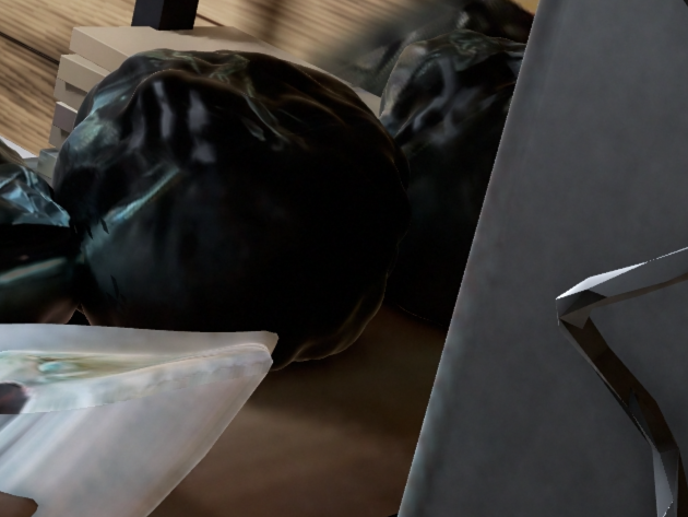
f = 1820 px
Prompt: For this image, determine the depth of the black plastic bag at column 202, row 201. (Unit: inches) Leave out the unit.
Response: 58.5

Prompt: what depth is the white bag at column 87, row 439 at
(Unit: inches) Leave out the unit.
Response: 42.4

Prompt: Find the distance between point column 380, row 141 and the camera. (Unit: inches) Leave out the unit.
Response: 62.8

